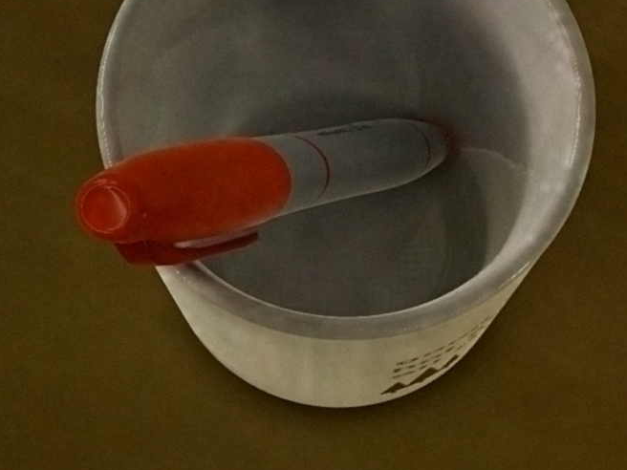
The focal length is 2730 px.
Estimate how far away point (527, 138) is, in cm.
55.2
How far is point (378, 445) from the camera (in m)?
0.59
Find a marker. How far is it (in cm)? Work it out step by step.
Location: (324, 166)
Edges: (345, 125), (362, 194)
Span in pixels = √((362 - 345)² + (194 - 125)²) = 71 px
True span ≈ 1.5 cm
Distance from the camera = focal length × true span / span in pixels = 2730 × 1.5 / 71 = 57.7 cm
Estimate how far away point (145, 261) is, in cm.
49.0
